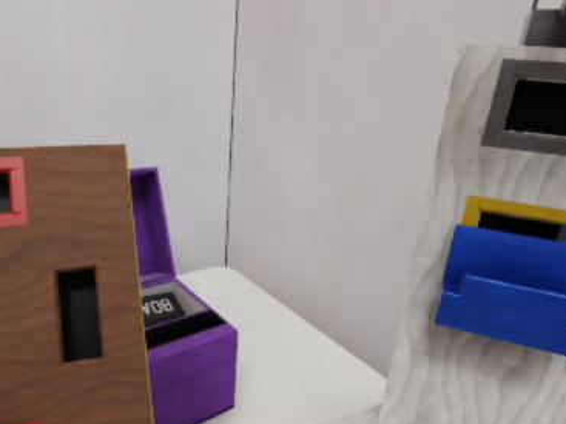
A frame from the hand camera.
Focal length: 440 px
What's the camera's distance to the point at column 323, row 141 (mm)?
538

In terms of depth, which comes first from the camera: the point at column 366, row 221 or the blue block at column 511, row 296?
blue block at column 511, row 296

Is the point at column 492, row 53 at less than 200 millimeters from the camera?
yes

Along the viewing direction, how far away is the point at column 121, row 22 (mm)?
544

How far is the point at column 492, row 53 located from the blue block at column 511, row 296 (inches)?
2.8

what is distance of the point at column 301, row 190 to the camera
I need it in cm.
57.9

